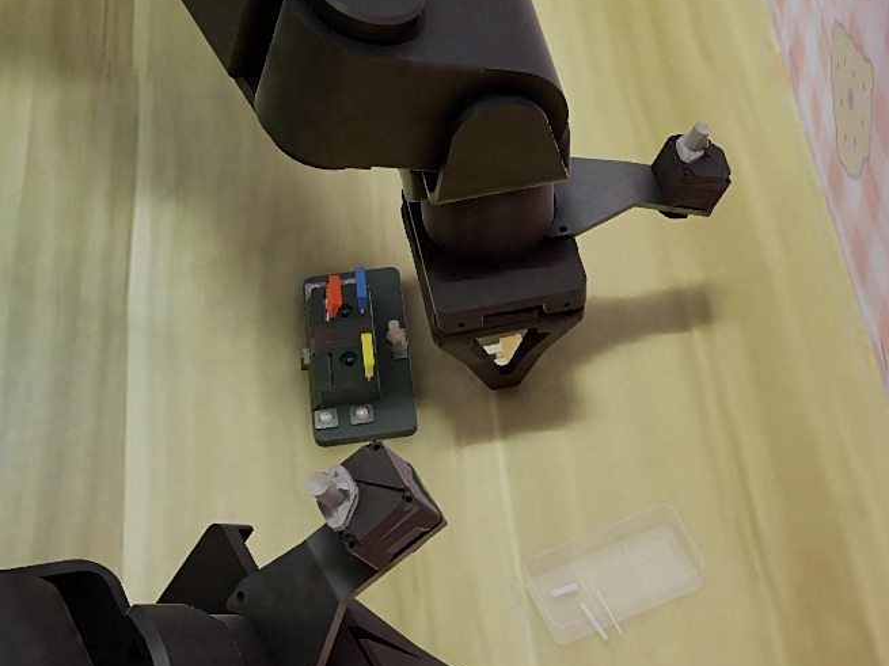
> For a two-finger grasp, how wide is the clear plastic box at (x=638, y=545) (meters)? Format: JSON
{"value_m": 0.040}
> What's the span of the clear plastic box at (x=638, y=545) along its longest direction (meters)? Format: JSON
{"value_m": 0.074}
> So how far away from us is the clear plastic box at (x=638, y=545) in this picture (meters)? Format: JSON
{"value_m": 0.783}
